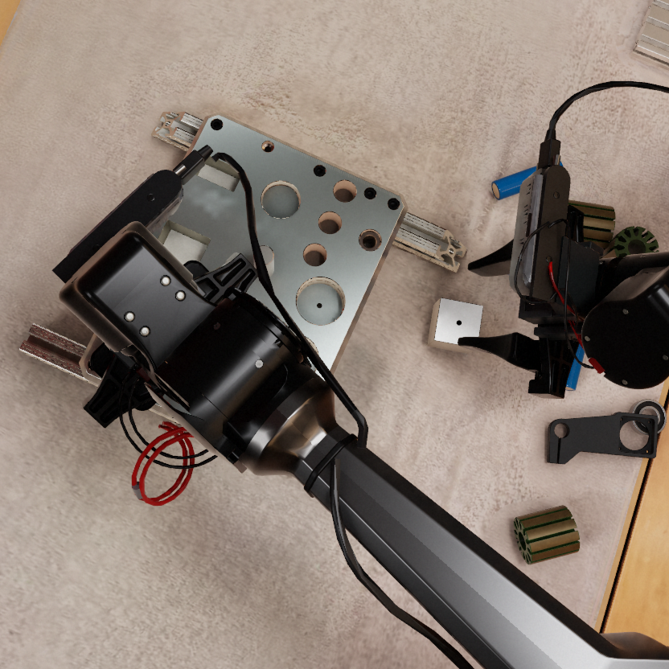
Input: Please report the distance between the lens and the black bracket seen at (591, 441).
1. 37.6 centimetres
2. 80.0 centimetres
Output: 2
Input: Depth-wise, which is further back, the ribbed cylinder seen at (537, 527) or pixel (140, 252)?
1. pixel (140, 252)
2. the ribbed cylinder seen at (537, 527)
Output: 2
Input: Which is at less depth: pixel (190, 277) or the silver square metal block seen at (467, 319)?
1. the silver square metal block seen at (467, 319)
2. pixel (190, 277)
Output: 2
Input: Let me know whether pixel (574, 252) is farther from the camera than 40 centimetres.
1. No
2. Yes
Output: 2
Input: The black bracket seen at (591, 441) from the ribbed cylinder seen at (537, 527), distance?
1. 9.4 centimetres
2. 18.4 centimetres
3. 35.7 centimetres
4. 4.9 centimetres
Output: 1
Input: I want the one farther from the camera, pixel (312, 322) or pixel (540, 227).
1. pixel (312, 322)
2. pixel (540, 227)
Output: 1
